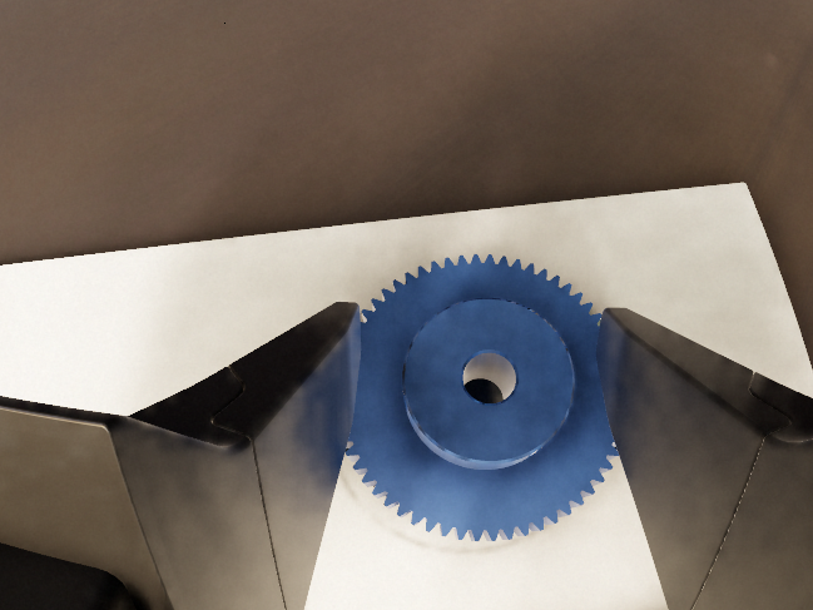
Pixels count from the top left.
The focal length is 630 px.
The arm's lateral step to align the jaws with point (274, 93) is 6cm to the left.
To center on point (386, 206), the arm must translate left.
The approach depth from the fingertips to point (386, 206) is about 6cm.
